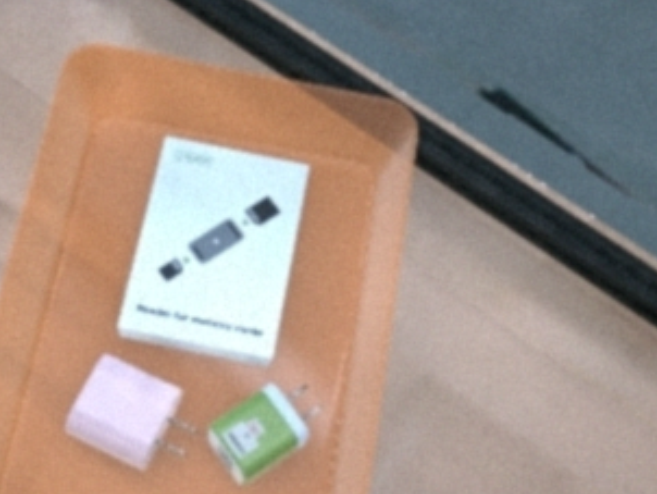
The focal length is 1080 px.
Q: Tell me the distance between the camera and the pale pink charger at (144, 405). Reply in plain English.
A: The pale pink charger at (144, 405) sits about 52.0 cm away.
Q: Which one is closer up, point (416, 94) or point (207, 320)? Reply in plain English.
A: Looks like point (207, 320).
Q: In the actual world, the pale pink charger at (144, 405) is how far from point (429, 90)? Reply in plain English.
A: 114.2 cm
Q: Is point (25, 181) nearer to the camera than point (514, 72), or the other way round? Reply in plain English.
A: Should be point (25, 181).
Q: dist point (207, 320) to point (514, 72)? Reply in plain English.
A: It comes to 116.1 cm.
